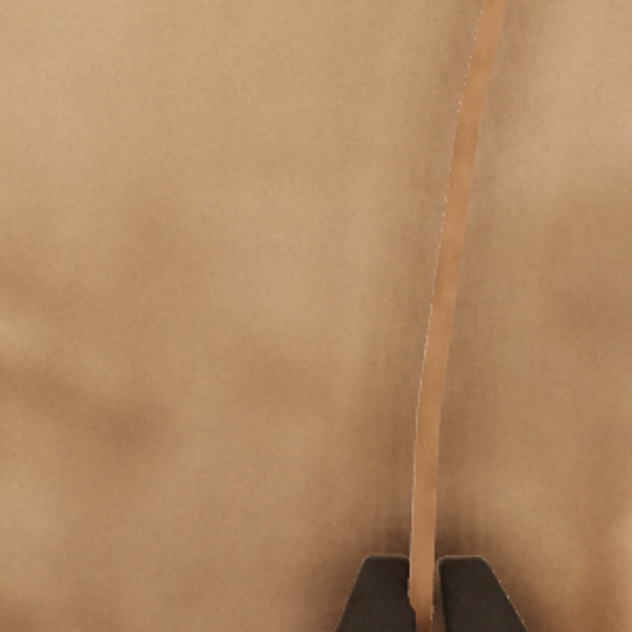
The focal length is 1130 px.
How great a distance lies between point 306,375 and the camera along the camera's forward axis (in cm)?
10.4

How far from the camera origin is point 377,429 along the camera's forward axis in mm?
104

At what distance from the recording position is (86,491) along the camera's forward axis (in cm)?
10.7

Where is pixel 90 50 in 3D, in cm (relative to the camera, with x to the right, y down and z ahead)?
(-2.0, -2.4, 9.9)

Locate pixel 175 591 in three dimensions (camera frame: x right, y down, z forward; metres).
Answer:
(-0.013, 0.025, 0.107)

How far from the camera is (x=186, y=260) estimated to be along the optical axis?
0.102 metres

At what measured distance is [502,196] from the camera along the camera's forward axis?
0.335 ft

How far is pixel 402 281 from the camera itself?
10.3 cm

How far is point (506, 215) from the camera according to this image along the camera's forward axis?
10.2 cm

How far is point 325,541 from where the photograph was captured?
106 mm

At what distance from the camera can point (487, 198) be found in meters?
0.102

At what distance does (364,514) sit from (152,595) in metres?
0.021

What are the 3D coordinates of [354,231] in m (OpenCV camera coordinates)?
(0.004, -0.008, 0.102)

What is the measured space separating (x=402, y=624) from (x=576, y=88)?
4.8cm

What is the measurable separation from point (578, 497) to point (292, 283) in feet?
0.107

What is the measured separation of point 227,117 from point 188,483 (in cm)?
3.4

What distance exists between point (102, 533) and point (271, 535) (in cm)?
1.6
